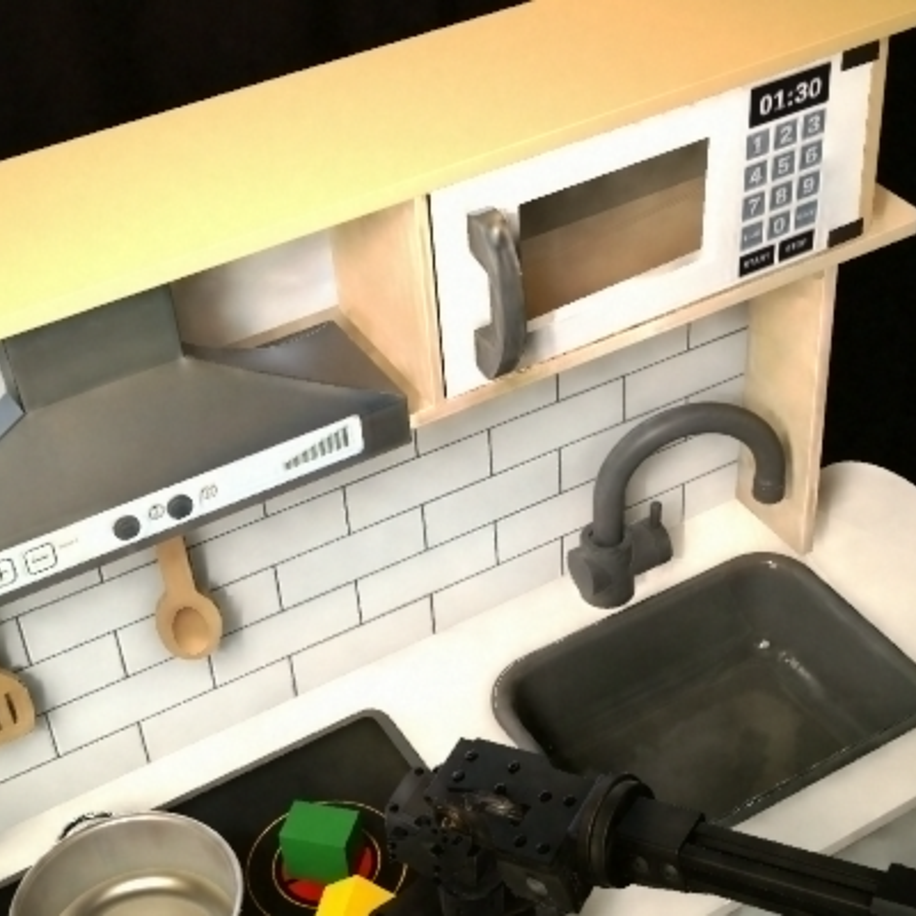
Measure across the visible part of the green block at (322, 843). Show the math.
Physical span ≈ 4.4 cm
Opposite edges: (315, 881), (329, 806)
Apparent span = sqrt((329 - 315)^2 + (881 - 806)^2) = 76 px
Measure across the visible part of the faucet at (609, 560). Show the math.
Physical span ≈ 6.2 cm
Opposite edges: (581, 597), (639, 522)
Apparent span = sqrt((639 - 581)^2 + (597 - 522)^2) = 95 px
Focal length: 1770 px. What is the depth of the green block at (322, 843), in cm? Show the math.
Distance from the camera = focal length * physical span / apparent span = 1770 * 4.4 / 76 = 102.5 cm
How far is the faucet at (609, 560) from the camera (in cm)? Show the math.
Distance from the camera = focal length * physical span / apparent span = 1770 * 6.2 / 95 = 115.5 cm
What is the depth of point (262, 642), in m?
1.06
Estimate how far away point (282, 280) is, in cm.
93.9
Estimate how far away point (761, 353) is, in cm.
114.3
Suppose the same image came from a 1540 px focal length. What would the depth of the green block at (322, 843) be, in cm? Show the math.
Distance from the camera = focal length * physical span / apparent span = 1540 * 4.4 / 76 = 89.2 cm
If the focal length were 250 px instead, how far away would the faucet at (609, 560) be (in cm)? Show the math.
Distance from the camera = focal length * physical span / apparent span = 250 * 6.2 / 95 = 16.3 cm
